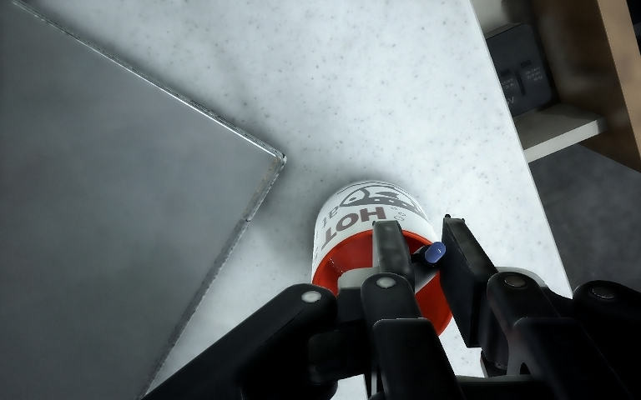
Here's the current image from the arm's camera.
From where the camera stands, is the spot at pixel (209,114) or the spot at pixel (632,240) closer?
Answer:
The spot at pixel (209,114).
The spot at pixel (68,287): less than 20 cm from camera?
Answer:
No.
Distance of the spot at pixel (209,114) relative to the spot at pixel (632,240)?
Answer:
131.2 cm.
What depth would a depth sensor at the camera report for the spot at pixel (277,200)?
Answer:
37.6 cm.
Which one is more in the foreground, the spot at pixel (41,154) or the spot at pixel (254,392)?
Answer:
The spot at pixel (254,392).
Estimate the real-world distance between the spot at pixel (254,392) and the spot at pixel (117,307).
Answer:
31.4 cm.
Is the spot at pixel (117,307) more distant from the camera than 70 cm?
Answer:
No.
